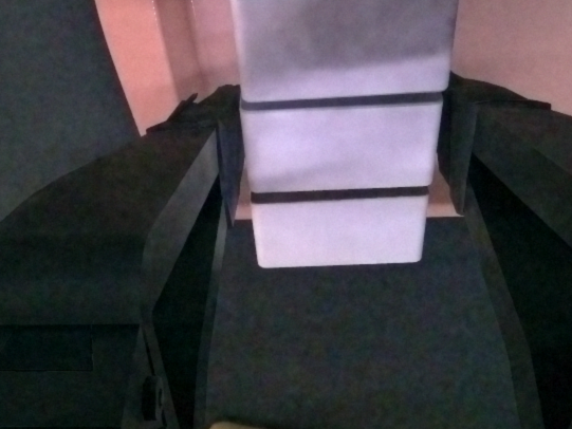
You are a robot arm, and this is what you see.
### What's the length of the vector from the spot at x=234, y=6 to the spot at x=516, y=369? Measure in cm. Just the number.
7.4

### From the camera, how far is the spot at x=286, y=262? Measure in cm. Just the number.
15.0

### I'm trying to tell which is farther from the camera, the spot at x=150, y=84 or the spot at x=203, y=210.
spot at x=150, y=84

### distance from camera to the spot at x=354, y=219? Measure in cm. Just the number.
14.0

